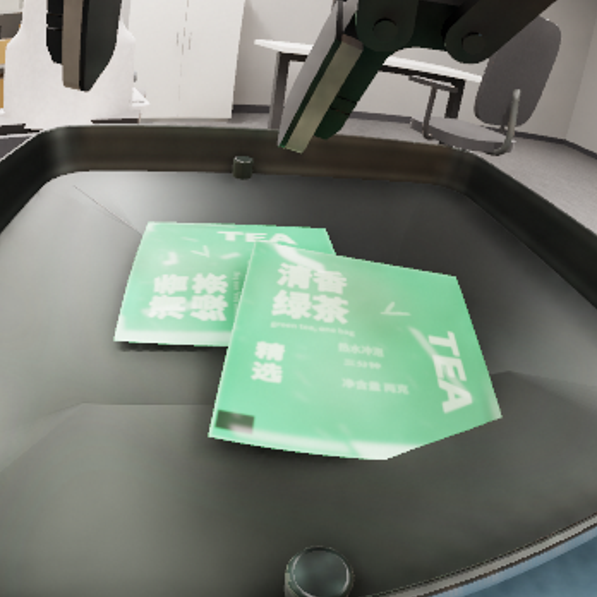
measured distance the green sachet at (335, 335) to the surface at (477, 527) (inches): 3
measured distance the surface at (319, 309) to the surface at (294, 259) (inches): 1
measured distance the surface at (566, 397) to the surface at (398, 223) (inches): 6
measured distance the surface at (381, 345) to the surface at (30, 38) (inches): 17
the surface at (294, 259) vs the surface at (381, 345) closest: surface at (381, 345)
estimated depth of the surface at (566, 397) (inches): 5
